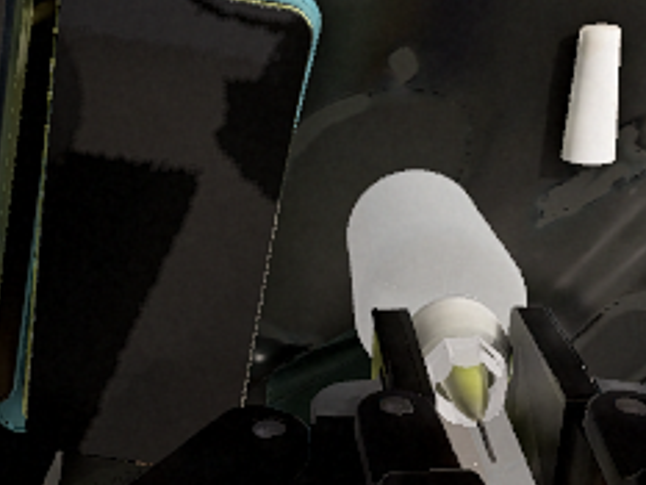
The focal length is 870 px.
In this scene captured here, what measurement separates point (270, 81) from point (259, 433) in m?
0.158

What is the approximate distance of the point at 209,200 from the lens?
266mm

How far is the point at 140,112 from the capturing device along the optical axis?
257mm

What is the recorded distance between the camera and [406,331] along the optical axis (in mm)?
154

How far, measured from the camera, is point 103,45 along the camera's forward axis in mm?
251

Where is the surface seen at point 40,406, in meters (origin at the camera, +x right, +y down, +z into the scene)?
(-0.096, 0.055, 0.286)

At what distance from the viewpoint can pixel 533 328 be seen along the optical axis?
155 millimetres

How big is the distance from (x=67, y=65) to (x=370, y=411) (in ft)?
0.560

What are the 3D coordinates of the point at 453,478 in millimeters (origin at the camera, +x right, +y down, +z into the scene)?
(15, 27, 99)

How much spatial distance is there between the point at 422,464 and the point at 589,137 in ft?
0.716

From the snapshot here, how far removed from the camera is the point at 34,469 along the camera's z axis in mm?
329

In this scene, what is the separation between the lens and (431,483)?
0.098m

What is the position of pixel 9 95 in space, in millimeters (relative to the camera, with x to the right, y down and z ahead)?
(-91, -42, 250)

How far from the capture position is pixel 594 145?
0.303 metres

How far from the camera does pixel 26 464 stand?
33.1 centimetres
